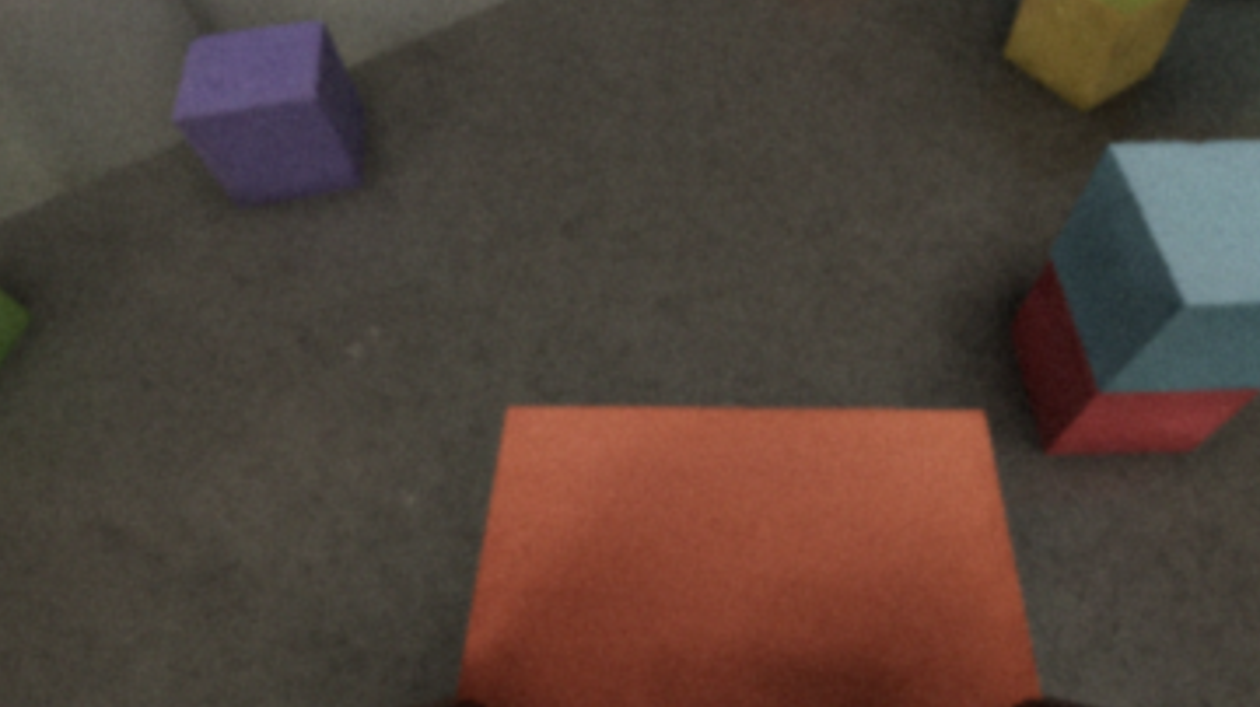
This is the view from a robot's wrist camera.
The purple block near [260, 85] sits 36.5 cm from the camera.
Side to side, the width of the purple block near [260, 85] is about 8.9 cm.
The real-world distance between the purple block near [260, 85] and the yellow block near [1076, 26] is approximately 40.3 cm.
